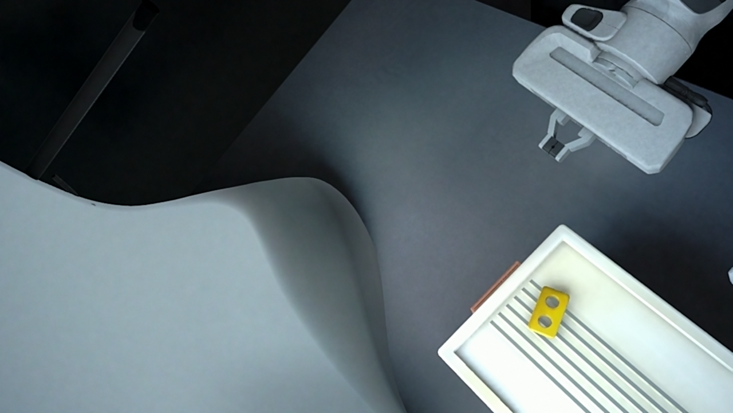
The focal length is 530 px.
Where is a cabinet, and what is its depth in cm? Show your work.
Pixel: (479, 302)
Edges: (471, 310), (519, 262)
Size in pixels = √((519 - 471)² + (310 - 262)²) = 68 px
Real size ≈ 7.0 cm
Distance = focal length · real size / size in pixels = 530 · 7.0 / 68 = 54.6 cm
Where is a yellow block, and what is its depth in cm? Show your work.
Pixel: (556, 319)
Edges: (540, 334), (557, 290)
Size in pixels = √((557 - 540)² + (334 - 290)²) = 47 px
Real size ≈ 4.5 cm
Distance = focal length · real size / size in pixels = 530 · 4.5 / 47 = 50.7 cm
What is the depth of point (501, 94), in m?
0.81
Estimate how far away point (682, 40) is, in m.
0.54
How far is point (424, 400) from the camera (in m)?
0.67
